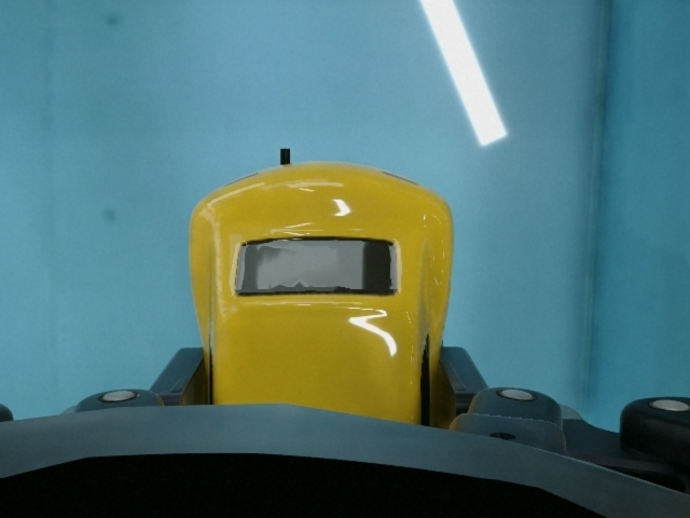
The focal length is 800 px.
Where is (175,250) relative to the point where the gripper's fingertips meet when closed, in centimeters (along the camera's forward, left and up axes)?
(12.1, 5.5, 3.0)

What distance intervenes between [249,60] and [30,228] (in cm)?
9.4

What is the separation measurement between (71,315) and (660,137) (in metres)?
0.200

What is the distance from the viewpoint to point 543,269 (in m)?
0.280

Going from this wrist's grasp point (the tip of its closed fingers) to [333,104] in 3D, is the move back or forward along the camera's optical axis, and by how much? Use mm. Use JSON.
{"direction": "forward", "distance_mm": 117}

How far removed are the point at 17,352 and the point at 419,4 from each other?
0.599 feet

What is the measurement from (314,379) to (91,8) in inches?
7.62

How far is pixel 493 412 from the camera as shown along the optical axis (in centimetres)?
9.9

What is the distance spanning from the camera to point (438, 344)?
136 mm

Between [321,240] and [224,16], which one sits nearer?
[321,240]

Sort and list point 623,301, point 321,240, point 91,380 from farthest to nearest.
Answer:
point 91,380
point 623,301
point 321,240

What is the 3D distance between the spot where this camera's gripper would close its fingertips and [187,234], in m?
0.135

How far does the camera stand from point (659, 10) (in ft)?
0.773

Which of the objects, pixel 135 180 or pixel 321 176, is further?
pixel 135 180

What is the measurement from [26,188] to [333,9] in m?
0.121

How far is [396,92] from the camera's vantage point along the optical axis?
27.2 cm

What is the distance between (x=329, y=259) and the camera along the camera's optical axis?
129mm

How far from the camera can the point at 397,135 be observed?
273 mm

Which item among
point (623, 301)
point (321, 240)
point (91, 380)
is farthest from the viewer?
point (91, 380)

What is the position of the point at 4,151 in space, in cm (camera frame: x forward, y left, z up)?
(27.0, 11.5, 3.6)

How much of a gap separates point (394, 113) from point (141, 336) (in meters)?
0.116

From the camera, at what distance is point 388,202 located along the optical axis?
13.4cm

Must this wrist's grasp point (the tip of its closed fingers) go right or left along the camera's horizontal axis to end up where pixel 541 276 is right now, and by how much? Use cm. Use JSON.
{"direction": "right", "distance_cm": 7.3}

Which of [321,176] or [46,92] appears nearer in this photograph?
[321,176]

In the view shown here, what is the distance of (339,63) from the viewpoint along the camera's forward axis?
0.886ft

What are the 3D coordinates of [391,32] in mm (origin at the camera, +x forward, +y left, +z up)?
(269, -16, 76)

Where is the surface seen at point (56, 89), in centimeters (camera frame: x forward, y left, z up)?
(26.9, 9.7, 5.7)
